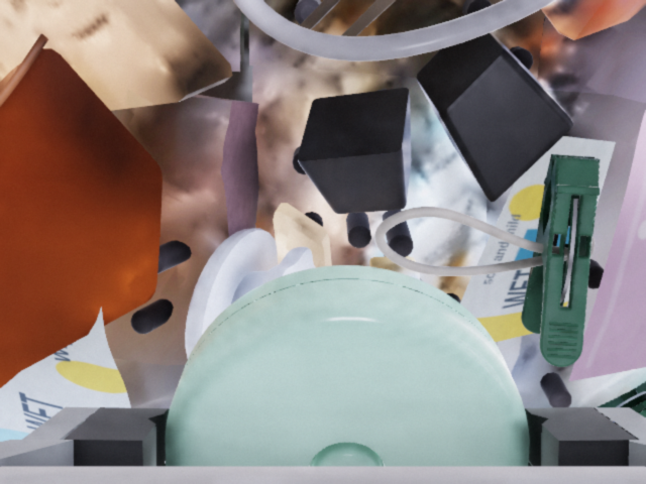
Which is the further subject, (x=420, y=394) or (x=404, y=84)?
(x=404, y=84)

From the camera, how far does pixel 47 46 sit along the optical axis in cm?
16.9

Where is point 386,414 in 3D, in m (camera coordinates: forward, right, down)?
(0.091, 0.008, 0.022)

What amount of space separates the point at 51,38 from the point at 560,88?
0.137 m

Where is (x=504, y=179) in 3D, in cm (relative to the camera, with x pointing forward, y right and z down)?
(18.0, 4.6, -1.6)

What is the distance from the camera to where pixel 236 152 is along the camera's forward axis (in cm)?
19.1

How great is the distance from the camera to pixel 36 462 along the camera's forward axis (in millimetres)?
79

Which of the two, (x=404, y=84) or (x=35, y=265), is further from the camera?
(x=404, y=84)

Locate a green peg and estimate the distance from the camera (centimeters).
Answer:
(550,272), 17.8 centimeters

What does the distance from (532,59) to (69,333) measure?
145 millimetres

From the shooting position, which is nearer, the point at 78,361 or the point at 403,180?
the point at 403,180

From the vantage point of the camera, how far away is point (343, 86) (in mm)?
201

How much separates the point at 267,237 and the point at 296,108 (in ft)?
0.124

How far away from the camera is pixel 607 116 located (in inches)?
8.04

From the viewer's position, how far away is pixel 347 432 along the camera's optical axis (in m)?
0.092

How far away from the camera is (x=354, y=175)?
6.88 inches

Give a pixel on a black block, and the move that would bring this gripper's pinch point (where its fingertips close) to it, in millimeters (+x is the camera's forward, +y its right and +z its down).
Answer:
(337, 139), offset (72, 0, -57)

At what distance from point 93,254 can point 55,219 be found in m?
0.014

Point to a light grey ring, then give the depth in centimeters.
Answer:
(480, 24), 14.6 centimeters

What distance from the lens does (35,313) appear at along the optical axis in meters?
0.182
